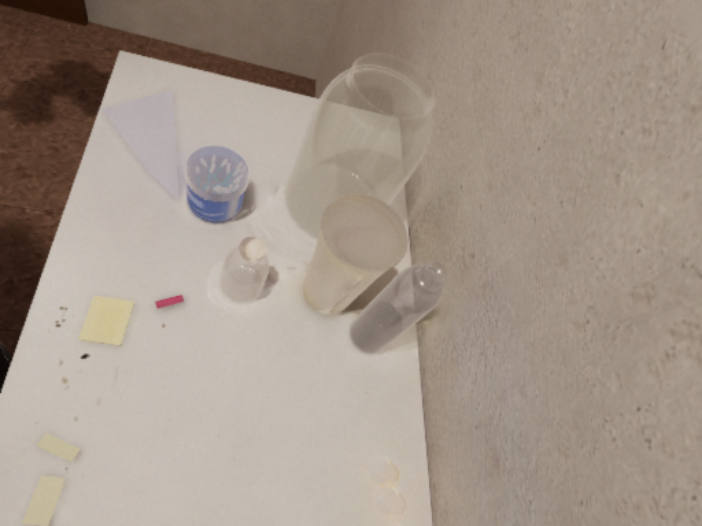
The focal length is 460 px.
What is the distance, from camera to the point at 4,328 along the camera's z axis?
121.0 centimetres

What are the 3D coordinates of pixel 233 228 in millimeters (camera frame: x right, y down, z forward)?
(-162, -48, 636)

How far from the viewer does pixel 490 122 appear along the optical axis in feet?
1.689

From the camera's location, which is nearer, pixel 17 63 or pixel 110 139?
pixel 110 139

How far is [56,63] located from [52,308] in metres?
1.537

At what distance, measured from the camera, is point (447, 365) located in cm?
54.7

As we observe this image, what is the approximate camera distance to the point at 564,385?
1.161 ft

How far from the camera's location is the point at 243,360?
0.557 meters

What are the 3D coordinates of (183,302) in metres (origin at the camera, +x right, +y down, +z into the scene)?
(-0.207, 0.048, 0.567)

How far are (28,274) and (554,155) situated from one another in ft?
4.618

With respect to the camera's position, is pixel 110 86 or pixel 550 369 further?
pixel 110 86

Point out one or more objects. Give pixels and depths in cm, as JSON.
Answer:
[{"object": "narrow yellow paper strip", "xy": [56, 448], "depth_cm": 45.8}, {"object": "large glass jar", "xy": [346, 130], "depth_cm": 50.1}, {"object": "grey water bottle", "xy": [413, 292], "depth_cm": 47.2}, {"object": "tall frosted container", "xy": [380, 241], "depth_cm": 51.6}]

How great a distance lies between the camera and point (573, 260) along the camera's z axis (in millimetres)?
360

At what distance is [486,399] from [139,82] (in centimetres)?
66.1

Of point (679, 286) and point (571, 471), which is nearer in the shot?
point (679, 286)

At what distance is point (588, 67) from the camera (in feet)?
1.209

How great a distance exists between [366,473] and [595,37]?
0.495 meters

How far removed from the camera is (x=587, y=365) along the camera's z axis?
13.12 inches
